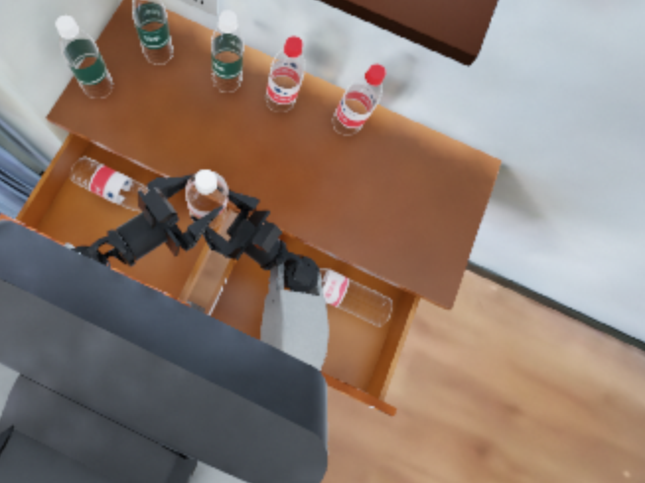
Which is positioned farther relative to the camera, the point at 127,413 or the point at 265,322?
the point at 265,322

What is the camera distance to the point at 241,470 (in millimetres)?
185

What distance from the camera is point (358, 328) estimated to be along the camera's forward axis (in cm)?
108.9

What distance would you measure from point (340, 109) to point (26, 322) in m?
0.820

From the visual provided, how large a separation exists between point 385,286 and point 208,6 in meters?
0.715

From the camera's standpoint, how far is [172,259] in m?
1.025

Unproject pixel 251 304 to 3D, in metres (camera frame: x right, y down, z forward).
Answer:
(-0.168, 0.131, 1.047)

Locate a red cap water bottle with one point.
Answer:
(281, 77)

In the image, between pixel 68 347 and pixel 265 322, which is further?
pixel 265 322

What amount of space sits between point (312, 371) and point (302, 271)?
643 mm

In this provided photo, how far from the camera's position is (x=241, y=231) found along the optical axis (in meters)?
0.802

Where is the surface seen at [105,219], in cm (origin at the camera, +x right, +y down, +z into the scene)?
(-49.2, -5.0, 100.5)

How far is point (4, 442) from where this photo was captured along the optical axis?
0.181 m

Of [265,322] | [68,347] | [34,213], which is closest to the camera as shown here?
[68,347]

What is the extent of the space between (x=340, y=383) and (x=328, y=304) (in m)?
0.186

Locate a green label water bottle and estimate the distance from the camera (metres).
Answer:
[150, 34], 0.826 metres

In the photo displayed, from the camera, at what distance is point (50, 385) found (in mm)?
177

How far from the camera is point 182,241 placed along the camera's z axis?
71.9cm

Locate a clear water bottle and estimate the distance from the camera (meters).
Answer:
[101,81], 0.846 meters

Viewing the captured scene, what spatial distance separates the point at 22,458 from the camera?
7.18 inches
